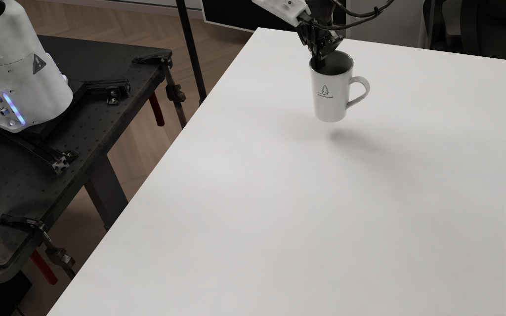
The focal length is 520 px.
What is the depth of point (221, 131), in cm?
115.3
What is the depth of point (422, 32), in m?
2.118
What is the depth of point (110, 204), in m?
1.258
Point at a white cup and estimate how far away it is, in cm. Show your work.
Location: (334, 72)
Edge pixels: (336, 50), (343, 118)
Apparent size = sqrt((343 - 336)^2 + (118 - 50)^2) = 68 px
Actual size ≈ 13.8 cm
Depth = focal length * actual size / apparent size = 520 * 13.8 / 68 = 105.5 cm
